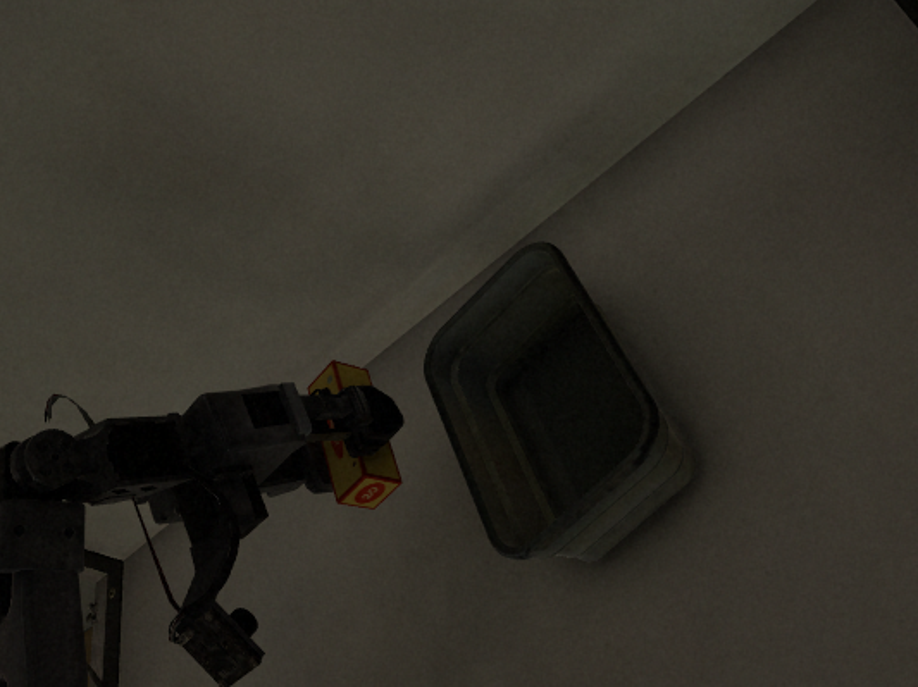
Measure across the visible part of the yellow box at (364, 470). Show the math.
True size: about 3.7 cm
Opposite edges: (330, 479), (395, 463)
Apparent size = sqrt((395 - 330)^2 + (479 - 463)^2) = 67 px
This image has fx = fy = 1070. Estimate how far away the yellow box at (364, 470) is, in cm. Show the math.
Depth = focal length * true size / apparent size = 1070 * 3.7 / 67 = 59.1 cm
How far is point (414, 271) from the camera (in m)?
0.723
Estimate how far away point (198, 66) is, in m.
0.581
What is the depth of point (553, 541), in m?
0.515
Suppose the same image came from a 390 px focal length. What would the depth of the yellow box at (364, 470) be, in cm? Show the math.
Depth = focal length * true size / apparent size = 390 * 3.7 / 67 = 21.5 cm
